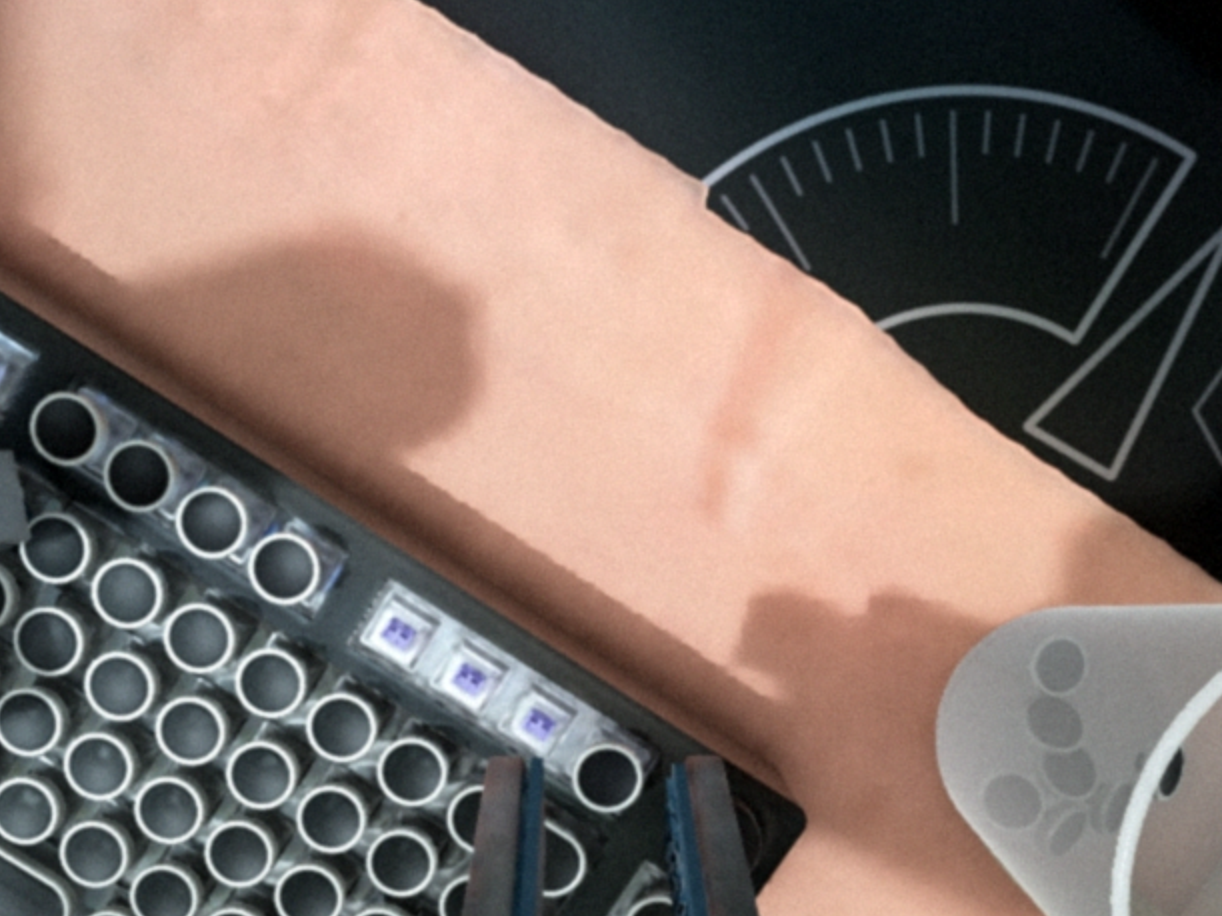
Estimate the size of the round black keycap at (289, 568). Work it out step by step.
Real size ≈ 1.7 cm
Edge pixels: (248, 568), (323, 568)
Size in the image = 323 - 248 = 75 px
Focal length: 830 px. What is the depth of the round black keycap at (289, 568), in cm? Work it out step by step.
Depth = focal length · real size / size in the image = 830 · 1.7 / 75 = 18.8 cm
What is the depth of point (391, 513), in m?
0.222
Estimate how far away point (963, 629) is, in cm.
22.4
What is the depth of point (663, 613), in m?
0.225
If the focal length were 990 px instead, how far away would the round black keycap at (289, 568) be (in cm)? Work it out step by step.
Depth = focal length · real size / size in the image = 990 · 1.7 / 75 = 22.4 cm
